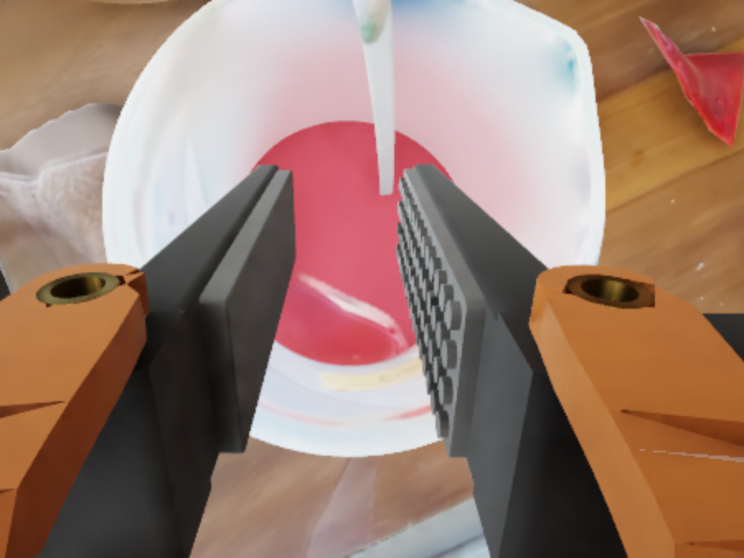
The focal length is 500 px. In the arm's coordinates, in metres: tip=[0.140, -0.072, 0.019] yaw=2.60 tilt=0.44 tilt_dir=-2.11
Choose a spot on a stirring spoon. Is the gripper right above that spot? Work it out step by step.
Stirring spoon: at (373, 5)
Where the gripper would land: (347, 247)
Offset right in the image: about 0.006 m
Offset up in the image: about 0.049 m
Image right, in the arm's axes = (cos(yaw), sin(yaw)) = (cos(2.60), sin(2.60)) = (-0.857, 0.516)
Image up, in the arm's axes = (-sin(yaw), cos(yaw)) = (-0.516, -0.857)
Move = offset right * image right + offset up * image up = 0.006 * (-0.857, 0.516) + 0.049 * (-0.516, -0.857) = (-0.030, -0.039) m
Goal = tip + move = (0.140, -0.072) + (-0.030, -0.039) = (0.110, -0.111) m
Length of the move = sqrt((-0.030)^2 + (-0.039)^2) = 0.049 m
Lined up (within 0.02 m)? 0.049 >= 0.02, so no
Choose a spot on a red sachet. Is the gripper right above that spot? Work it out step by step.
Red sachet: at (718, 93)
Where the gripper would land: (347, 247)
Offset right in the image: about 0.169 m
Offset up in the image: about 0.074 m
Image right, in the arm's axes = (cos(yaw), sin(yaw)) = (cos(2.60), sin(2.60)) = (-0.857, 0.516)
Image up, in the arm's axes = (-sin(yaw), cos(yaw)) = (-0.516, -0.857)
Move = offset right * image right + offset up * image up = 0.169 * (-0.857, 0.516) + 0.074 * (-0.516, -0.857) = (-0.183, 0.024) m
Goal = tip + move = (0.140, -0.072) + (-0.183, 0.024) = (-0.043, -0.048) m
Length of the move = sqrt((-0.183)^2 + 0.024^2) = 0.185 m
Lined up (within 0.02 m)? 0.185 >= 0.02, so no
